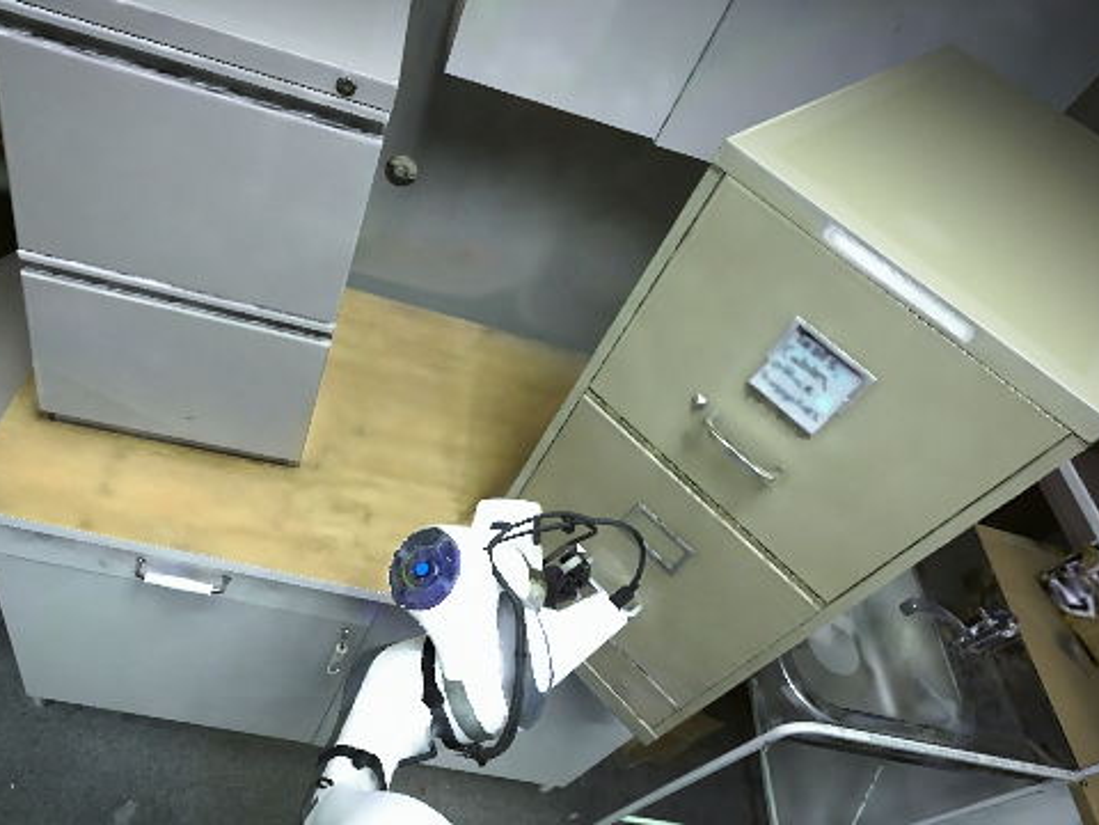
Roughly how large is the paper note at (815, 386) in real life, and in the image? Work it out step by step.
Physical size ≈ 7.7 cm
Opposite edges: (775, 353), (840, 408)
Apparent size = √((840 − 775)² + (408 − 353)²) = 85 px
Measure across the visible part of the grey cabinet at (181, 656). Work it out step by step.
Physical size ≈ 60.3 cm
Opposite edges: (5, 622), (338, 687)
Apparent size = √((338 − 5)² + (687 − 622)²) = 339 px
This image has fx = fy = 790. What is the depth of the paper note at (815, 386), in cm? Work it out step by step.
Depth = focal length × physical size ÷ apparent size = 790 × 7.7 ÷ 85 = 71.6 cm
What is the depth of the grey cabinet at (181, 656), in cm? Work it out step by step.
Depth = focal length × physical size ÷ apparent size = 790 × 60.3 ÷ 339 = 140.5 cm
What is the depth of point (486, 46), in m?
1.245
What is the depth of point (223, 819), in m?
1.721
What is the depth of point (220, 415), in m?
1.148
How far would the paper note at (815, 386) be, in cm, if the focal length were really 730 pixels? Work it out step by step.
Depth = focal length × physical size ÷ apparent size = 730 × 7.7 ÷ 85 = 66.1 cm
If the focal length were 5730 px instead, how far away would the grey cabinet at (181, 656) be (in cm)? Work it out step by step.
Depth = focal length × physical size ÷ apparent size = 5730 × 60.3 ÷ 339 = 1019.2 cm
